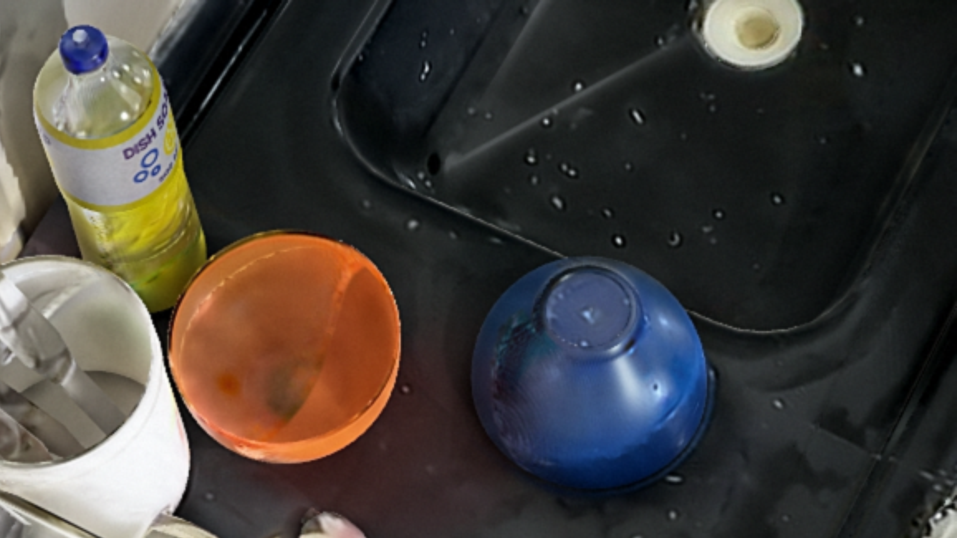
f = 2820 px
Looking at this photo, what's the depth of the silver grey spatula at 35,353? 4.5 ft
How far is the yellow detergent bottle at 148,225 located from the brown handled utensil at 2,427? 0.4 ft
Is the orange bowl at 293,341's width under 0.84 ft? yes
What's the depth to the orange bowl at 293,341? 4.8 ft
